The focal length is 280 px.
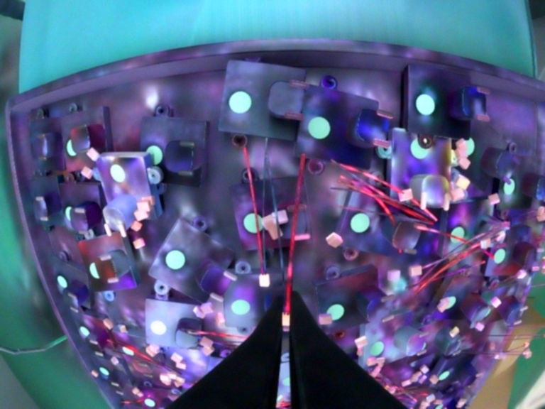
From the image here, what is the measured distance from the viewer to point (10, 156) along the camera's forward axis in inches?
5.16

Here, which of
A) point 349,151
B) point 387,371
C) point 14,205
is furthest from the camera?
point 14,205

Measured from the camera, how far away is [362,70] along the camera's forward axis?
12.4 cm

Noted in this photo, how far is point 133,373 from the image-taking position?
0.659 feet

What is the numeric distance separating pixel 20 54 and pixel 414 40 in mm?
281

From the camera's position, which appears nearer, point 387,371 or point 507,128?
point 507,128

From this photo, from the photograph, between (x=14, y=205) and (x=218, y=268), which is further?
(x=14, y=205)

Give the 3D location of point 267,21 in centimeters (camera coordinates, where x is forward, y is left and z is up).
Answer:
(12.7, 0.3, 9.8)

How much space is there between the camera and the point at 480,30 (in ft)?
0.378

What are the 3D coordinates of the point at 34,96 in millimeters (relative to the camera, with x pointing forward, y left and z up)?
(119, 149, 68)

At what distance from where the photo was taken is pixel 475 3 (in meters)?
0.110

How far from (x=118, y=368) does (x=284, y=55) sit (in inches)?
10.52

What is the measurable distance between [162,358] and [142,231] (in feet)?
0.348

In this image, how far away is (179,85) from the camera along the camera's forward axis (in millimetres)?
131

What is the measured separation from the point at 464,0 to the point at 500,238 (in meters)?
0.147

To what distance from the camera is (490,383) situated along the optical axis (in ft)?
1.742

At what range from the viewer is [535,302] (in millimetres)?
984
